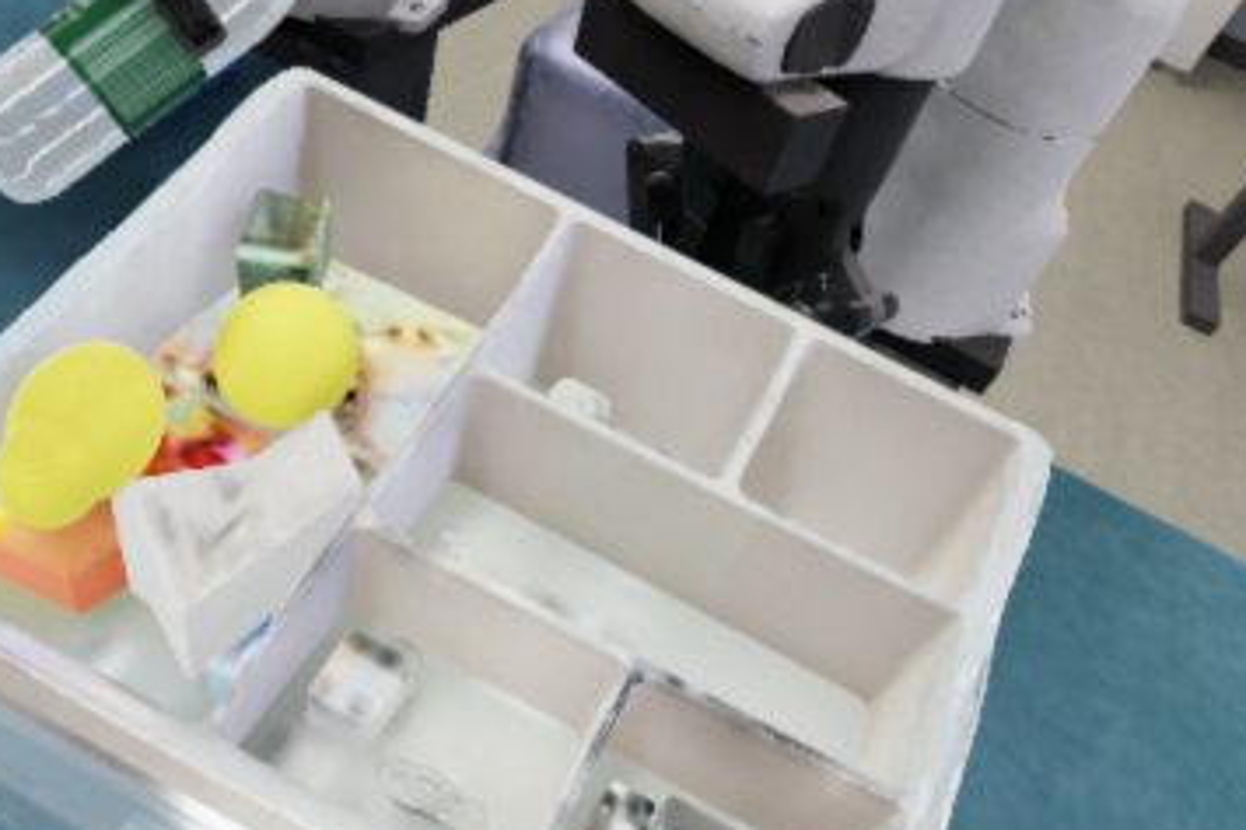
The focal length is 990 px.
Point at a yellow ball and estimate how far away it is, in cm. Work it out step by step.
Pixel: (285, 376)
Endpoints: (285, 283), (285, 427)
Apparent size = 427 - 283 = 144 px
Physical size ≈ 3.1 cm
Distance = focal length * physical size / apparent size = 990 * 3.1 / 144 = 21.3 cm
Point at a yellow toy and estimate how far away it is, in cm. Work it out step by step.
Pixel: (40, 464)
Endpoints: (3, 505), (146, 362)
Apparent size = sqrt((146 - 3)^2 + (505 - 362)^2) = 202 px
Physical size ≈ 3.9 cm
Distance = focal length * physical size / apparent size = 990 * 3.9 / 202 = 19.1 cm
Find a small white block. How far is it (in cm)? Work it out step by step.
Pixel: (341, 688)
Endpoints: (331, 731), (389, 644)
Apparent size = sqrt((389 - 331)^2 + (731 - 644)^2) = 105 px
Physical size ≈ 2.1 cm
Distance = focal length * physical size / apparent size = 990 * 2.1 / 105 = 19.8 cm
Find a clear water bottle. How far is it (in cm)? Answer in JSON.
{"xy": [57, 113], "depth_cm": 47.3}
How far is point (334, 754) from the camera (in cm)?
20.4
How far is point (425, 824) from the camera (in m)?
0.198
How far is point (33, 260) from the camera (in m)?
0.534
